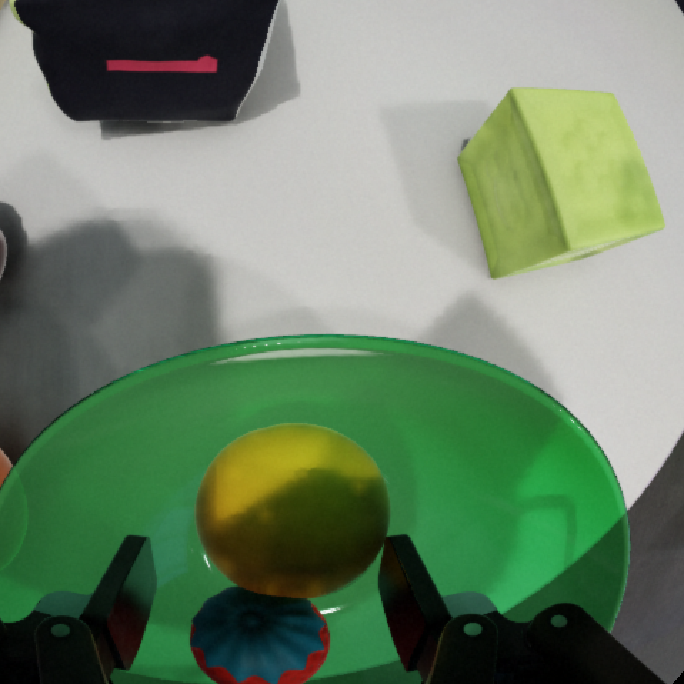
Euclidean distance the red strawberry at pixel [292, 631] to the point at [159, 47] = 0.175 m
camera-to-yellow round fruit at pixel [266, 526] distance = 0.092 m
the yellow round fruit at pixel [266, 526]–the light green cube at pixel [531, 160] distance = 0.128 m
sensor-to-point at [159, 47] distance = 0.082 m
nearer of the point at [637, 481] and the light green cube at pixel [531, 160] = The light green cube at pixel [531, 160]
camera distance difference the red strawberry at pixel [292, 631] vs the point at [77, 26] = 0.031 m
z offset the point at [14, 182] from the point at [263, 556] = 0.038 m
